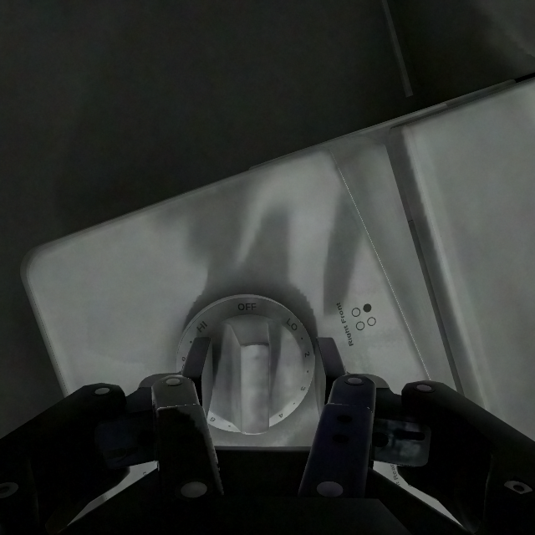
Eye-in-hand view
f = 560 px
Query: Please report the left/right offset of the surface at x=487, y=360 from the gripper. Measure in mm. Use signs: + is left.
Result: -112
Query: In the left-right direction, how far is the surface at x=374, y=349 from the fingers (mm)? Positive means left.
Result: -45
Query: In the tool frame, what is the left/right and up/down move toward the surface at x=9, y=418 (mm)? Use signs: + is left and up.
Result: (127, -55)
Query: how far do the fingers have to go forward to get to the surface at x=487, y=360
Measure in mm.
Result: 69
